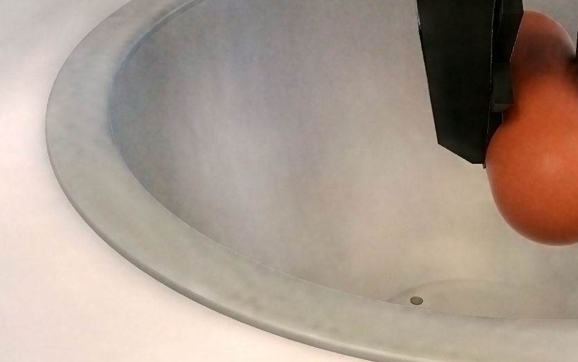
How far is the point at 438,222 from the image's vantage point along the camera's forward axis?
303 millimetres

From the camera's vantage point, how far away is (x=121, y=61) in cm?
25.4

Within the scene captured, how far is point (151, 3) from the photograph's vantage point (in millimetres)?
276

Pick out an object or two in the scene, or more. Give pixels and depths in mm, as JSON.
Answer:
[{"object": "toy sausage", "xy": [533, 175], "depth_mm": 214}]

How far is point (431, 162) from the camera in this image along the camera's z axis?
30.9 centimetres

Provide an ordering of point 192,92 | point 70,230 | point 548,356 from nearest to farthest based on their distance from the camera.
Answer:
point 548,356, point 70,230, point 192,92

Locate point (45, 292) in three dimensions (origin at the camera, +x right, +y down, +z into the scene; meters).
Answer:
(-0.035, 0.016, 0.193)

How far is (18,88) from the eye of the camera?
24.8cm

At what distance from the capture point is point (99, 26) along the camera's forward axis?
0.267 metres

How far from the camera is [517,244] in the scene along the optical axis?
11.78 inches

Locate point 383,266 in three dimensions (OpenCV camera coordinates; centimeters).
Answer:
(2.1, 1.9, 29.4)

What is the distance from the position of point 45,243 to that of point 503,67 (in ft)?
0.264

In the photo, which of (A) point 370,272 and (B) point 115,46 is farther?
(A) point 370,272

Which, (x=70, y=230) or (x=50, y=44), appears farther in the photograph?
(x=50, y=44)

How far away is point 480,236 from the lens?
0.301 metres

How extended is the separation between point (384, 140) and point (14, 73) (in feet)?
0.305

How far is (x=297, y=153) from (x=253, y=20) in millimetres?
31

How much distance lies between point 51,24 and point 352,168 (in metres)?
0.077
